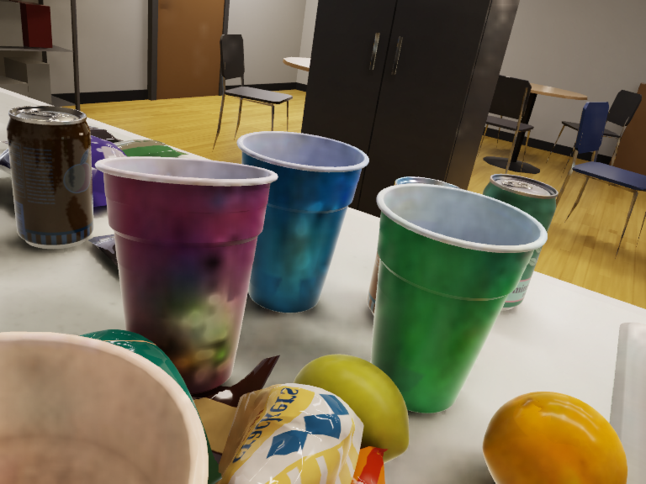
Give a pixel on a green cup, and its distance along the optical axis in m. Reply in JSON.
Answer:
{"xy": [431, 324], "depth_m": 0.270}

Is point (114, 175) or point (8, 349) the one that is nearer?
point (8, 349)

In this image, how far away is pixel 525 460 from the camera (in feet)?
0.747

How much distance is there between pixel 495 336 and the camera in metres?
0.397

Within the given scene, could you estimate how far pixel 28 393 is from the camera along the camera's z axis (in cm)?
13.8

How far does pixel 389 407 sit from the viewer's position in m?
0.240

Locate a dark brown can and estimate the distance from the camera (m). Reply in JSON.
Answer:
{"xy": [59, 207], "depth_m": 0.400}

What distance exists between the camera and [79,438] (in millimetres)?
143

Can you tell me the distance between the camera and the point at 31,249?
16.25 inches

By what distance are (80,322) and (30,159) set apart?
0.135 m

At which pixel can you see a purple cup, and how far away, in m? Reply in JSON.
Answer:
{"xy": [218, 205], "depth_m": 0.240}

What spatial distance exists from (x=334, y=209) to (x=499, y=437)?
0.171 metres

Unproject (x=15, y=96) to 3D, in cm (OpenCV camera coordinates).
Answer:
(-52.6, -25.0, 87.7)

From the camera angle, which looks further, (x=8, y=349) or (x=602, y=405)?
(x=602, y=405)

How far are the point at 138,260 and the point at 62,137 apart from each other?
18.9cm

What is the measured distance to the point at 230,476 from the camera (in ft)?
0.586

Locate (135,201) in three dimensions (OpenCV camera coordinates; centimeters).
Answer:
(-8.7, -1.9, 23.6)

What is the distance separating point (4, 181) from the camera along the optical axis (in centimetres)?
53.0

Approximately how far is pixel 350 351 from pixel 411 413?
64 mm

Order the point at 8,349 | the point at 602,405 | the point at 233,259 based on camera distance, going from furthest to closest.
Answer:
the point at 602,405, the point at 233,259, the point at 8,349
